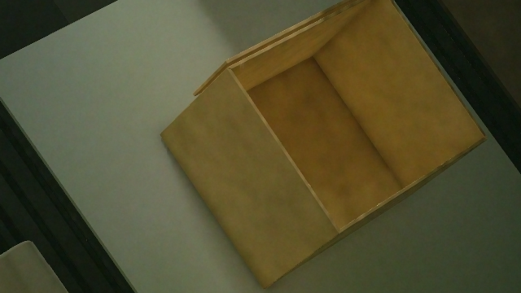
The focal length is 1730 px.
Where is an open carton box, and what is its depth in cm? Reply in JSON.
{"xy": [304, 180], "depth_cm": 170.6}
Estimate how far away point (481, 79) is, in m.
2.126
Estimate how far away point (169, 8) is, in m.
1.923
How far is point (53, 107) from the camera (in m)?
1.794
